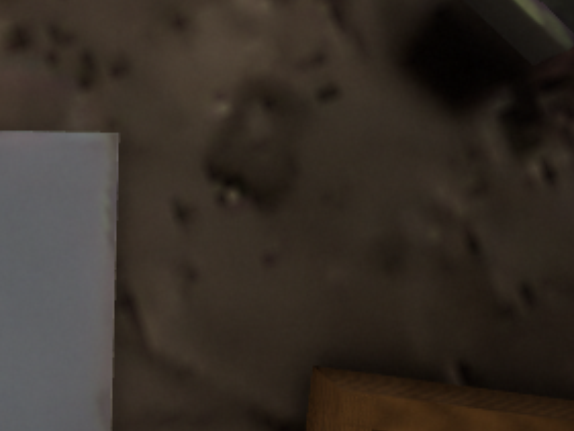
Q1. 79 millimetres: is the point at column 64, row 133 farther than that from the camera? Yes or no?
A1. Yes.

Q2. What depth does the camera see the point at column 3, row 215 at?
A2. 140 millimetres.

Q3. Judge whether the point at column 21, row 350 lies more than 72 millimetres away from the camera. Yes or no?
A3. Yes.

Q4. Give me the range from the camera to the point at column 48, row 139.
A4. 143 millimetres.

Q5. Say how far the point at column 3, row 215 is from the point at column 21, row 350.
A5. 38 millimetres.

